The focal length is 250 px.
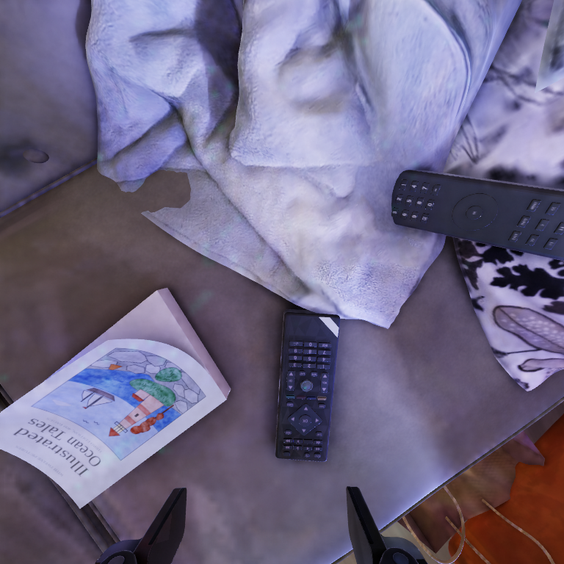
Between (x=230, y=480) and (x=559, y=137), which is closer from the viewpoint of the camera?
(x=559, y=137)

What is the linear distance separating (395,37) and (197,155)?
18.2 centimetres

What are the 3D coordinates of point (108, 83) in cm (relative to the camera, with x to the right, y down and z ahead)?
(-14.7, -16.9, 21.3)

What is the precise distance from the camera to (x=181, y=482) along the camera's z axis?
27.8cm

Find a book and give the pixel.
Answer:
(125,399)

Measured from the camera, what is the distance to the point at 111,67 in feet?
0.648

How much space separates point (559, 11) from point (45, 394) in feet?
1.311

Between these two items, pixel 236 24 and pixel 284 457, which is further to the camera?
pixel 284 457

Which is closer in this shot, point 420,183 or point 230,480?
point 420,183

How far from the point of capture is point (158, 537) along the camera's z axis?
3.82 inches

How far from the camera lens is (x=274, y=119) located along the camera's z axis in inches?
7.41

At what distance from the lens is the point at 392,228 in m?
0.252

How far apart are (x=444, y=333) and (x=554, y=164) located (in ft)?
0.577

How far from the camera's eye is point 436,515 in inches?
18.96

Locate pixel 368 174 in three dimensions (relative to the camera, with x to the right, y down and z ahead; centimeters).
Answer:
(7.8, -9.7, 22.7)

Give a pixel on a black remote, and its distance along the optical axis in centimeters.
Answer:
(299, 404), 25.4 centimeters

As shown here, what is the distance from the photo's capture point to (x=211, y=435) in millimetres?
272

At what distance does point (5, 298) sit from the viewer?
0.267m

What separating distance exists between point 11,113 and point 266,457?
1.332 ft
